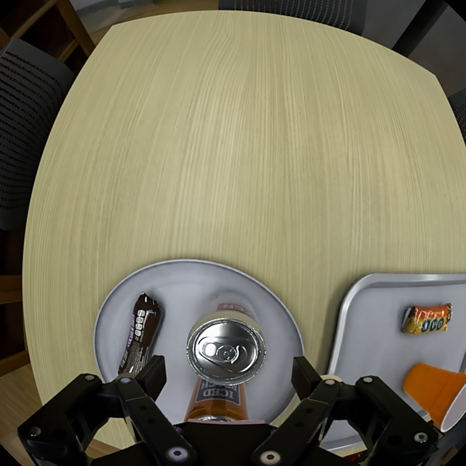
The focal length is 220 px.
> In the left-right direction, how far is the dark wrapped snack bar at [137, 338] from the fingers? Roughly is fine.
10 cm left, roughly.
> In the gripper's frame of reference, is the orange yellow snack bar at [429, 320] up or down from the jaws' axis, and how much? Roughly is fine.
Move the gripper 3 cm down.
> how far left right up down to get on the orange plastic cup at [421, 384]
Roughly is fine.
About 28 cm right and 13 cm down.
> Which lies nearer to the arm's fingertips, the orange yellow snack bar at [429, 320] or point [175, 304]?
Pretty sure it's point [175, 304].
